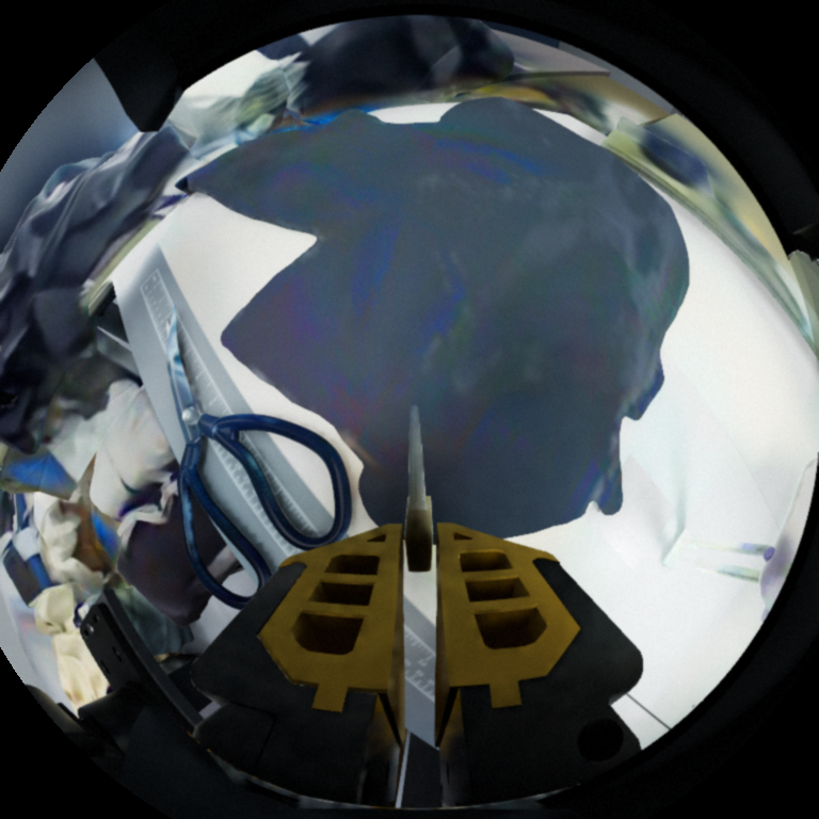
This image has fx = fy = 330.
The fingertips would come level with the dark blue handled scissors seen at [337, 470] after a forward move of 2.5 inches.
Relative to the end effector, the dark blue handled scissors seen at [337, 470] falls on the left.
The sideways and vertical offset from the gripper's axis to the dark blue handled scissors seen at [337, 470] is 1.6 inches to the left and 0.9 inches down.
